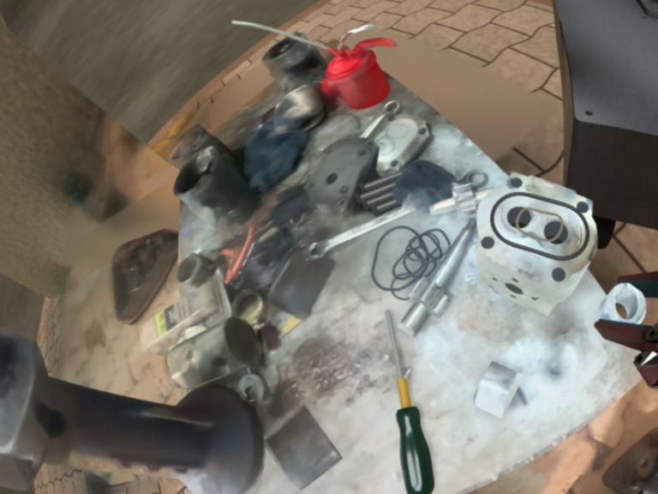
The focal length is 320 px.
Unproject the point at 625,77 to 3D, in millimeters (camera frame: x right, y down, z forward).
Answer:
(398, -228, 244)

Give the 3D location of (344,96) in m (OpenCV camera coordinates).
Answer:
(0.030, -0.284, 0.549)

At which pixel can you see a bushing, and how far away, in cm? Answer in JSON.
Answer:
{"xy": [619, 292], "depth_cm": 17.0}

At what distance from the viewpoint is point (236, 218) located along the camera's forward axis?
22.22 inches

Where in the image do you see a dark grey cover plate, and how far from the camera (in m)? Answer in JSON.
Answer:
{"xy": [343, 165], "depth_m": 0.475}

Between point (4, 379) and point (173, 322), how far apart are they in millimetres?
353

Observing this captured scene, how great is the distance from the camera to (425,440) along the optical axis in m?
0.259

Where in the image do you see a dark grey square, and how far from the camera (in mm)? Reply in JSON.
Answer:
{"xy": [302, 466], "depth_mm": 312}

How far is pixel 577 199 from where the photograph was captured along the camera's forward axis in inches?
8.72

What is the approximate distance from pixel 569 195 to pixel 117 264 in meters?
1.795

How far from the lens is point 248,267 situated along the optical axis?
0.508 meters

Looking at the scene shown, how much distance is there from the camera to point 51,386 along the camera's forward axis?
19.0cm

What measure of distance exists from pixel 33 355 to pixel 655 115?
2.269 feet

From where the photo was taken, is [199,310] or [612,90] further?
[199,310]

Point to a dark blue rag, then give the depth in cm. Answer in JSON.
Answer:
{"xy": [265, 162], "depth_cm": 57.0}

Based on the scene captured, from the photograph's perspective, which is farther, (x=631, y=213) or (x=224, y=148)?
(x=224, y=148)

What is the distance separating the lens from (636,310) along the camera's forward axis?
15.9 cm

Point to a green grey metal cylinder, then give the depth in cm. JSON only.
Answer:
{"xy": [198, 361], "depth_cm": 37.6}

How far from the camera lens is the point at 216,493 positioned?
0.303m

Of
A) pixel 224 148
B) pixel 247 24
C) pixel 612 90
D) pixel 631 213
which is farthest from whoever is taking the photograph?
pixel 224 148

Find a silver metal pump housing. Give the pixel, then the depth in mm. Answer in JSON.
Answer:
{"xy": [546, 281], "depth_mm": 212}

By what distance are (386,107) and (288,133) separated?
7.71 inches

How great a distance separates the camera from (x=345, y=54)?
0.486 meters
